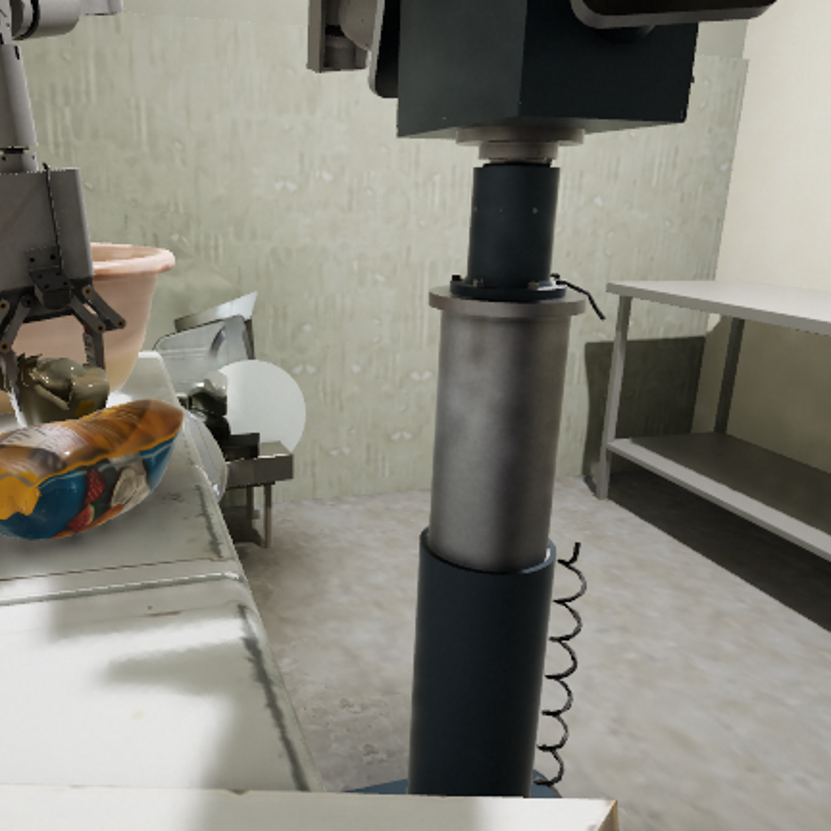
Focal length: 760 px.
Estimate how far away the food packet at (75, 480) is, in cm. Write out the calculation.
Actual span ≈ 8.1 cm
Opposite edges: (61, 421), (87, 528)
Span in pixels = √((87 - 61)² + (528 - 421)²) = 110 px
Distance = focal length · actual span / span in pixels = 760 · 8.1 / 110 = 56.0 cm
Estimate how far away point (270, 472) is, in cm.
256.5
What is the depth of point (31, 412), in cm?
68.3
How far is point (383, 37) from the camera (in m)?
0.877
